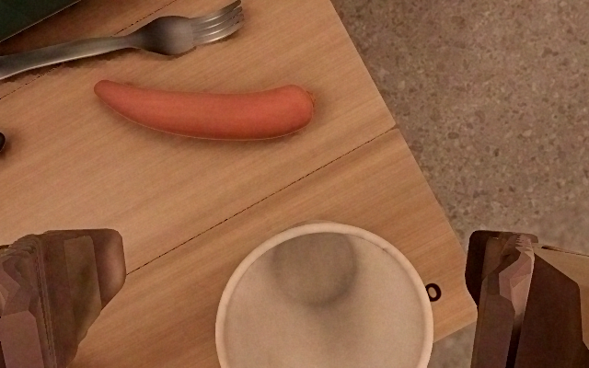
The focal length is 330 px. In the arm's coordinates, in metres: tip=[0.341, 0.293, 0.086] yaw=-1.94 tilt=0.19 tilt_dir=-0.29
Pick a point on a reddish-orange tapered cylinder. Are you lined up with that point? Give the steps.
Reddish-orange tapered cylinder: at (258, 119)
Where the gripper would land: (290, 234)
Gap right in the picture ≈ -0.022 m
Gap up in the picture ≈ 0.057 m
Picture right, in the arm's axes = (cos(yaw), sin(yaw)) = (cos(-1.94), sin(-1.94)) = (-0.361, -0.933)
Picture up, in the arm's axes = (-sin(yaw), cos(yaw)) = (0.933, -0.361)
Move = gap right × picture right + gap up × picture up = -0.022 × (-0.361, -0.933) + 0.057 × (0.933, -0.361) = (0.061, 0.000) m
New position = tip + move = (0.341, 0.293) + (0.061, 0.000) = (0.402, 0.293) m
Distance to move = √(0.061² + 0.000²) = 0.061 m
Lined up (within 0.02 m)? 0.061 ≥ 0.02, so no
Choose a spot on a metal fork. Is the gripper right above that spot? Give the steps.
Metal fork: at (198, 28)
Where the gripper would land: (290, 234)
Gap right in the picture ≈ -0.066 m
Gap up in the picture ≈ 0.124 m
Picture right, in the arm's axes = (cos(yaw), sin(yaw)) = (cos(-1.94), sin(-1.94)) = (-0.361, -0.933)
Picture up, in the arm's axes = (-sin(yaw), cos(yaw)) = (0.933, -0.361)
Move = gap right × picture right + gap up × picture up = -0.066 × (-0.361, -0.933) + 0.124 × (0.933, -0.361) = (0.140, 0.017) m
New position = tip + move = (0.341, 0.293) + (0.140, 0.017) = (0.481, 0.310) m
Distance to move = √(0.140² + 0.017²) = 0.141 m
Lined up (within 0.02 m)? 0.141 ≥ 0.02, so no
